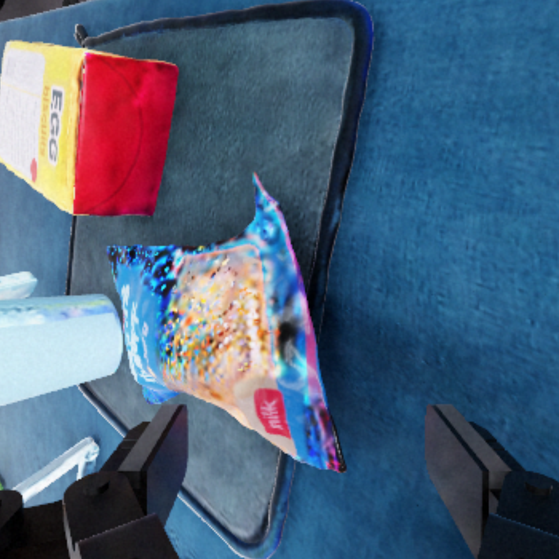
To center the blue snack bag at (240, 291) on the gripper's axis, what sideways and vertical motion is required? [cm] Answer: 2.7 cm to the left, 3.4 cm up
Is the light blue cup at (50, 355) rightward of where the gripper currently is? Answer: no
Tell me the sideways distance I'd have to cover to line up with the wire rack at (59, 465). [cm] Answer: 19.5 cm to the left
How far must you still advance to be level with the blue snack bag at (240, 291)? [cm] Answer: roughly 5.7 cm
Tell me whether the spot at (7, 281) sits left of the fingers. Answer: yes
